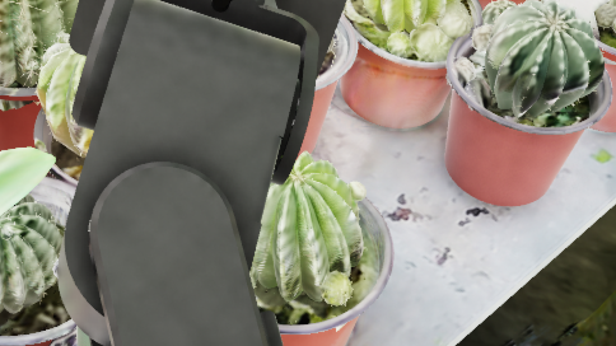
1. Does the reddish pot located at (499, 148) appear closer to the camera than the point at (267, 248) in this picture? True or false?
False.
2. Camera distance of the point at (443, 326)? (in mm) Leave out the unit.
709
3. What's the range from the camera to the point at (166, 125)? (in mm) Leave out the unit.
336
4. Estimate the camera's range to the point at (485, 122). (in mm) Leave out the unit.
726
